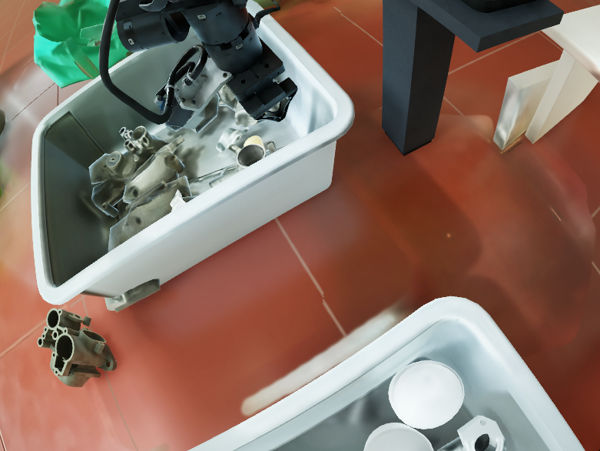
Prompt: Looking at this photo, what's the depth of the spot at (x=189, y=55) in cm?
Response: Around 36.6cm.

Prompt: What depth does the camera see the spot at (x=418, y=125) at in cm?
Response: Around 39.1cm.

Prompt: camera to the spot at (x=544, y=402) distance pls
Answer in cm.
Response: Around 18.8cm.

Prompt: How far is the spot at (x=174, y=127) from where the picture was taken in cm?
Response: Around 48.8cm.

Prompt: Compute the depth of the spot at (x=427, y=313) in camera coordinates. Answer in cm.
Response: Around 23.2cm.

